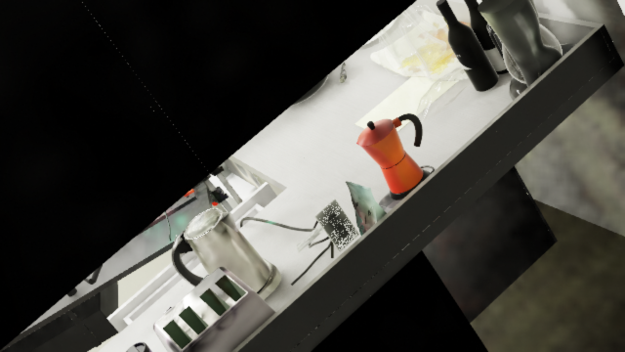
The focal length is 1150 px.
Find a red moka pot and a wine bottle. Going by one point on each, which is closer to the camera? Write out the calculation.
Red moka pot: at (385, 135), depth: about 287.3 cm
Wine bottle: at (475, 58), depth: about 317.1 cm
Depths: 287.3 < 317.1
Closer to the camera: red moka pot
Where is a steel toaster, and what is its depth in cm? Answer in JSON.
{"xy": [182, 328], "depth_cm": 275.6}
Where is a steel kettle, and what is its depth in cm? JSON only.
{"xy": [228, 242], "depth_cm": 293.5}
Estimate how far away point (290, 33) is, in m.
2.572
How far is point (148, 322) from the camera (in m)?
3.237
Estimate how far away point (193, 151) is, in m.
2.533
